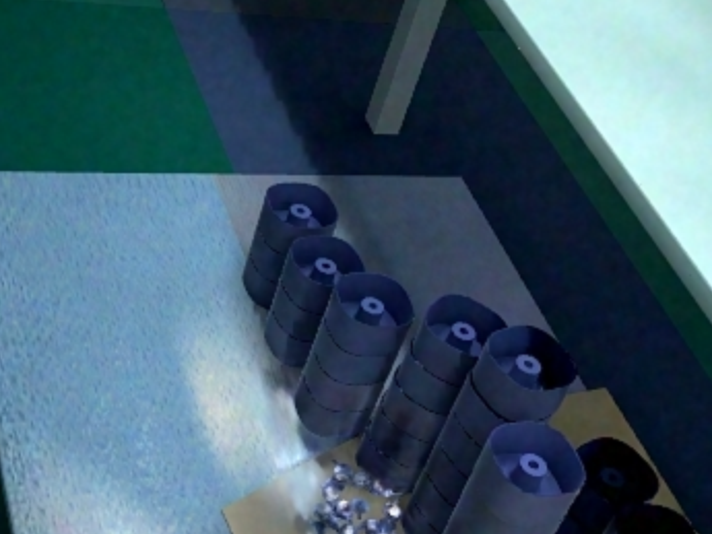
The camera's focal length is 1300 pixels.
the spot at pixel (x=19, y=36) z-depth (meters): 1.81
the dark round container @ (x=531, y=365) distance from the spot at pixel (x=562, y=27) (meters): 0.31
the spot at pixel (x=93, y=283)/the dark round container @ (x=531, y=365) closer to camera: dark round container @ (x=531, y=365)
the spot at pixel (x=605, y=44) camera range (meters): 1.16
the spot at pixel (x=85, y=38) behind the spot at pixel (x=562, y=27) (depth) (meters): 0.70
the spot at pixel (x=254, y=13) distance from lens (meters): 2.04
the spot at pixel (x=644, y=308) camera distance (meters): 1.74
